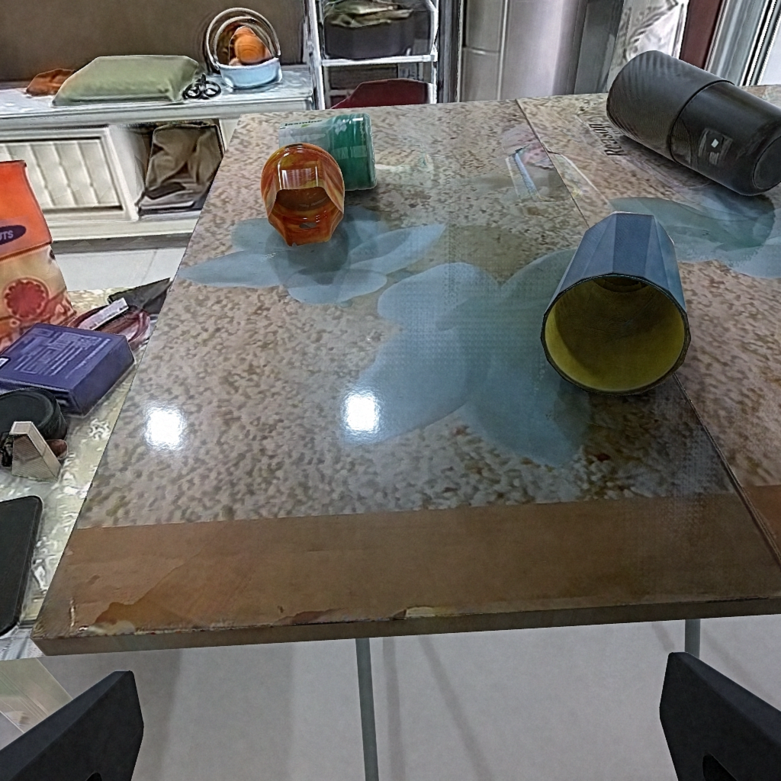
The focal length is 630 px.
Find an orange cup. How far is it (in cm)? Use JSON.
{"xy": [290, 185], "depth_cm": 47.7}
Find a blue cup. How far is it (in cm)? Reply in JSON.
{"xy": [631, 331], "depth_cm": 40.6}
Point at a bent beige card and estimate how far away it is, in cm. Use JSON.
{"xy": [26, 436], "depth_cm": 69.2}
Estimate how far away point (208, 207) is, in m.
0.577
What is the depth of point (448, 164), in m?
0.629
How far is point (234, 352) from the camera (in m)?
0.415
